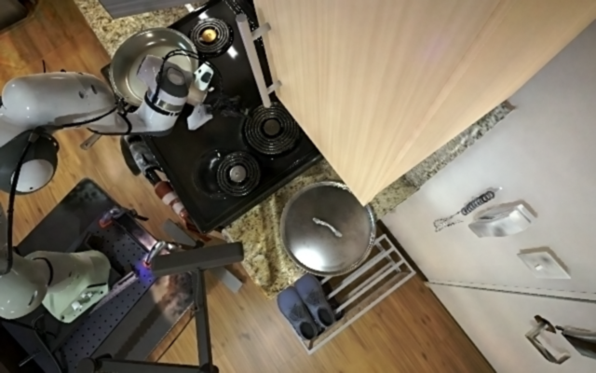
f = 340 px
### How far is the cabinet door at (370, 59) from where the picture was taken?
25.1 centimeters

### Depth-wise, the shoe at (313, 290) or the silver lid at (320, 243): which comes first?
the silver lid

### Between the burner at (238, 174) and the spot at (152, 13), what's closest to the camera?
the burner at (238, 174)

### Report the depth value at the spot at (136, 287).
109.9 centimeters

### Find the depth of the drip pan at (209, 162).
117.6 centimeters

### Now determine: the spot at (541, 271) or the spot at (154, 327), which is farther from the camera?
the spot at (154, 327)

